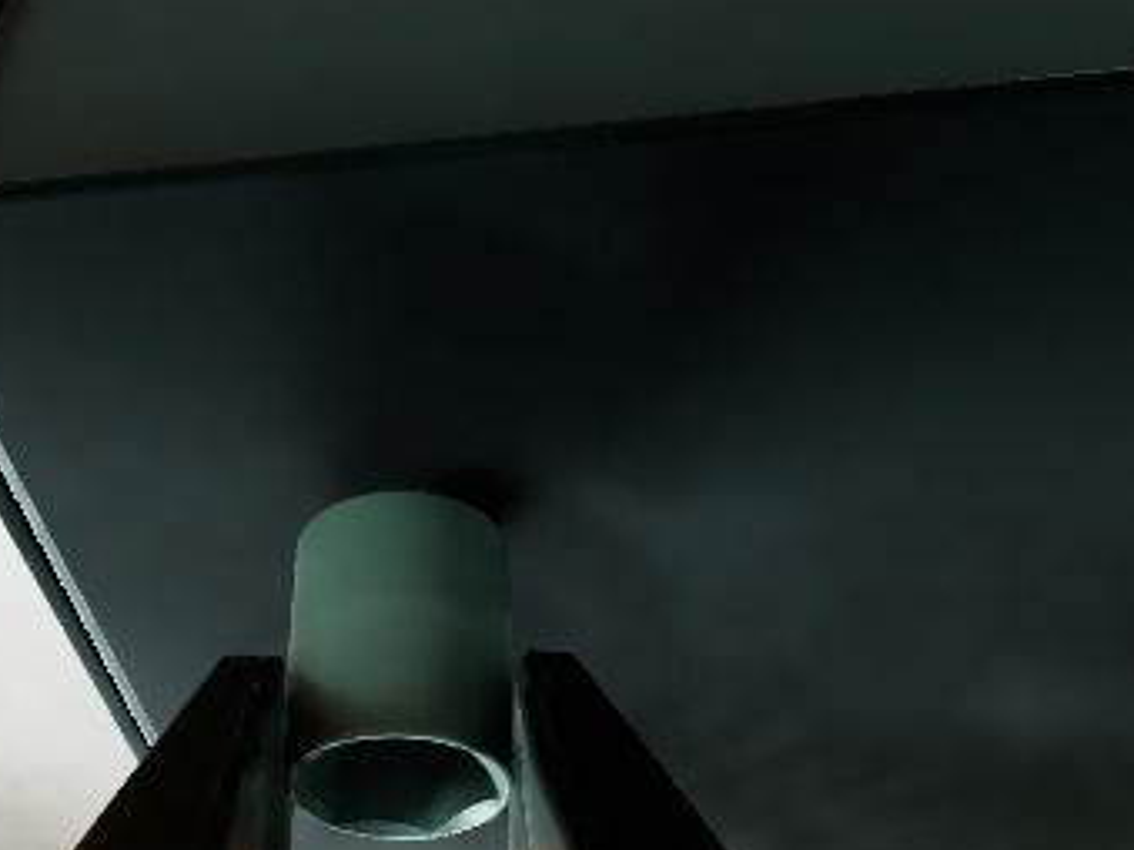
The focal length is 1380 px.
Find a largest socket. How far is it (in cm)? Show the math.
Location: (406, 620)
Edge pixels: (398, 488), (398, 839)
Size in the image = 839 - 488 = 351 px
Real size ≈ 2.4 cm
Depth = focal length × real size / size in the image = 1380 × 2.4 / 351 = 9.4 cm
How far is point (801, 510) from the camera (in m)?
0.105
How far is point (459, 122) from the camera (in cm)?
9.5
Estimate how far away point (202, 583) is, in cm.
11.8
